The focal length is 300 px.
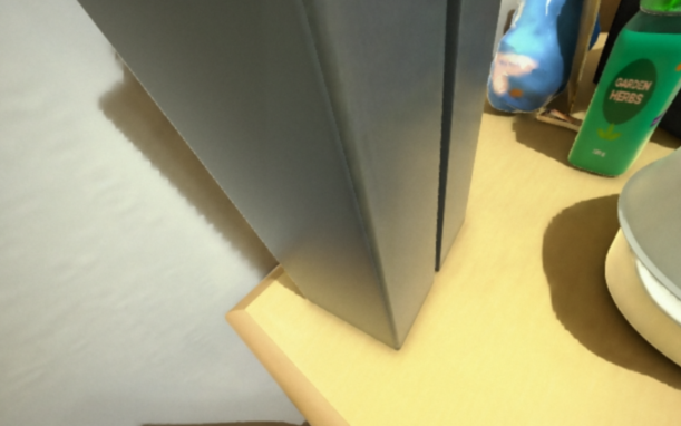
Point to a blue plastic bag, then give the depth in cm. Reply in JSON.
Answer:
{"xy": [525, 86], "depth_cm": 45.0}

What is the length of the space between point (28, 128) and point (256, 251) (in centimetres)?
23.2

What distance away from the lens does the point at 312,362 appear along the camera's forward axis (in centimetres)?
30.6

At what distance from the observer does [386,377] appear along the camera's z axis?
28.0cm

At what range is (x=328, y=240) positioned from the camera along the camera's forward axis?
178 mm

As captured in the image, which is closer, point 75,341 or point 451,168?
point 451,168

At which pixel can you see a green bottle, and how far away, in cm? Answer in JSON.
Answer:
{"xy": [670, 37], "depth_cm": 26.7}

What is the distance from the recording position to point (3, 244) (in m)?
0.21

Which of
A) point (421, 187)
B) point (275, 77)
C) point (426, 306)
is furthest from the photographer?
point (426, 306)

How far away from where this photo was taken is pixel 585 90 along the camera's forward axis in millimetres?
506

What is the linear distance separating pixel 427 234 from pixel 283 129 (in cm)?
16.1

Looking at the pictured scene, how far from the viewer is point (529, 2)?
42.3 centimetres

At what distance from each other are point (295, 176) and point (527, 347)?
27.1cm

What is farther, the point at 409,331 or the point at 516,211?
the point at 516,211

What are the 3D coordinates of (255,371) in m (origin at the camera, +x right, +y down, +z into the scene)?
(-0.136, 0.254, 0.471)

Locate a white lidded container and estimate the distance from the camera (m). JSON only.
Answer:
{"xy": [679, 322], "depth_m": 0.187}

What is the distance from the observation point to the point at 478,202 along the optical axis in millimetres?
397

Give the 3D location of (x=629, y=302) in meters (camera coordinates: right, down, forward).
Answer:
(0.245, 0.076, 0.250)

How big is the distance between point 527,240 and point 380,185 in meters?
0.29

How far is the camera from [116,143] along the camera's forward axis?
0.755ft
